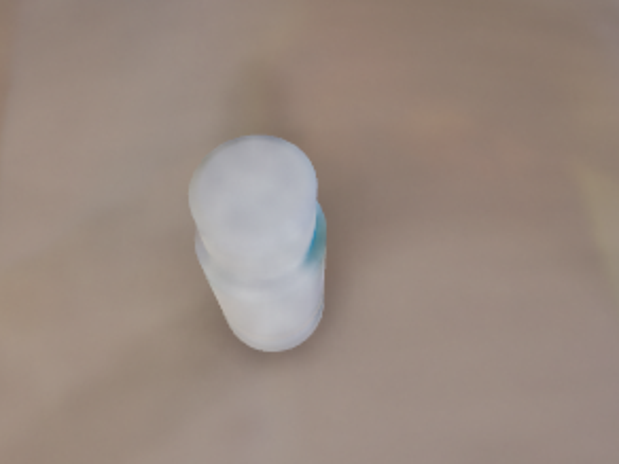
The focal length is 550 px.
distance from the small white tube at x=280, y=297 to pixel x=516, y=329?
(a) 18.8 centimeters
(b) 7.3 centimeters
(c) 11.7 centimeters
(d) 30.0 centimeters
(b) 7.3 centimeters
distance from pixel x=7, y=390 to pixel x=571, y=30?
(a) 23.6 centimeters
(b) 16.5 centimeters
(a) 23.6 centimeters
distance from pixel x=439, y=81 to pixel x=329, y=126?
(a) 16.3 centimeters
(b) 4.3 centimeters
(c) 31.9 centimeters
(d) 8.4 centimeters
(b) 4.3 centimeters
distance from pixel x=611, y=121 to pixel x=196, y=316?
(a) 3.9 centimeters
(b) 7.8 centimeters
(c) 1.9 centimeters
(d) 15.6 centimeters
(d) 15.6 centimeters
how far away is the small white tube at x=280, y=297 from the camera in this shot
(a) 10.5 centimeters
(b) 6.8 centimeters
(a) 10.5 centimeters
